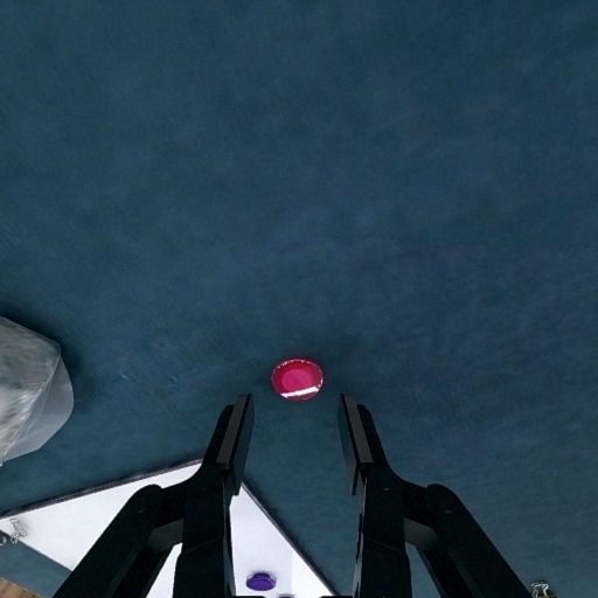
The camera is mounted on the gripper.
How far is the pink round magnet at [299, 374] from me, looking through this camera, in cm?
13.4
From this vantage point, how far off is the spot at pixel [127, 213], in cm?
10.5
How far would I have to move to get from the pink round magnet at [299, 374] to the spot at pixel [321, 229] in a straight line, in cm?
8.0
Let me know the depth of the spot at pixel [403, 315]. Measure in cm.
12.6
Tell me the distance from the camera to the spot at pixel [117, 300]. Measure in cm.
12.2
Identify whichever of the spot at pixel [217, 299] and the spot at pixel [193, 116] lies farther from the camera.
spot at pixel [217, 299]
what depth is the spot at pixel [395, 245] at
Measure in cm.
11.1
